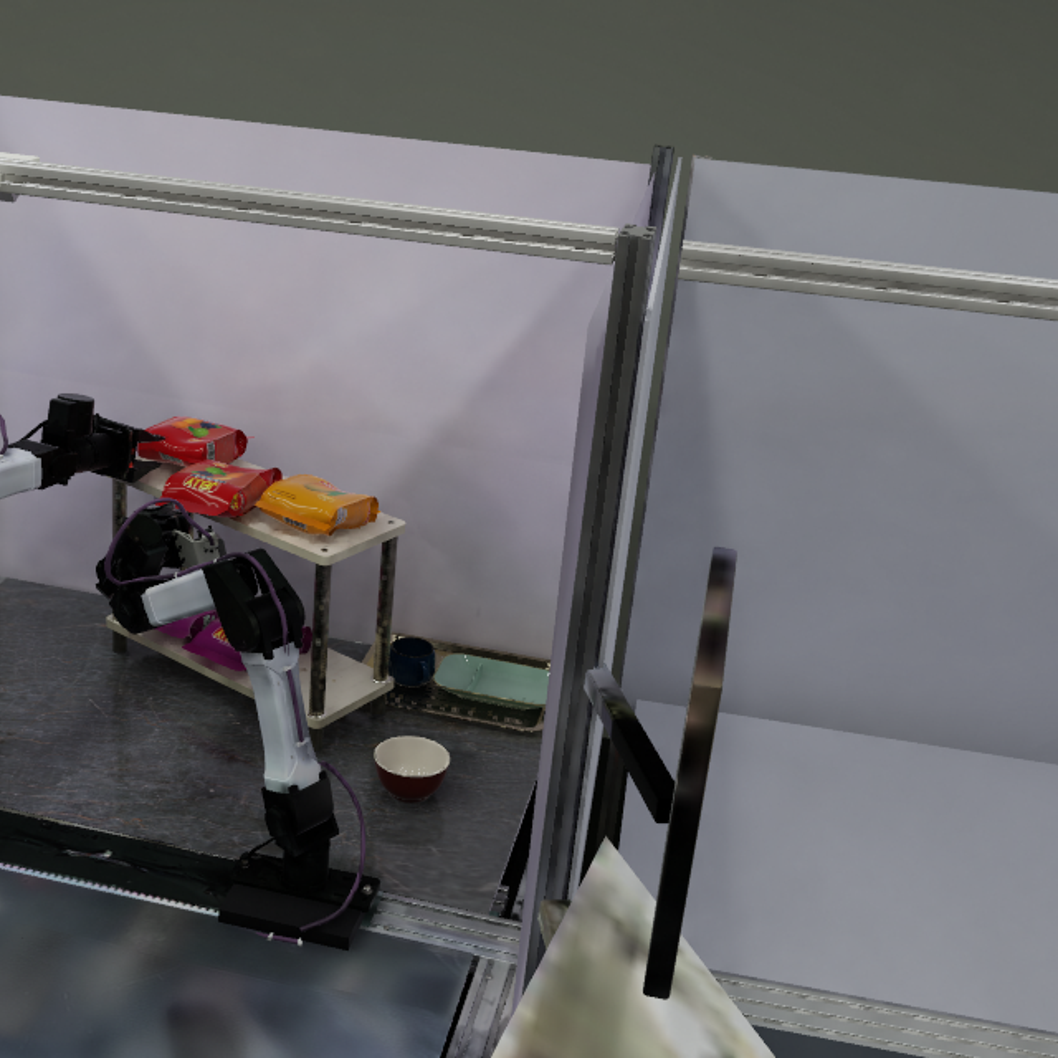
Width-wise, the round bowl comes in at 0.11 m.
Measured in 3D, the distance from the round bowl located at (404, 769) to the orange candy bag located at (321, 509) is 0.43 m.
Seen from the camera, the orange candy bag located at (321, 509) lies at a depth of 2.31 m.
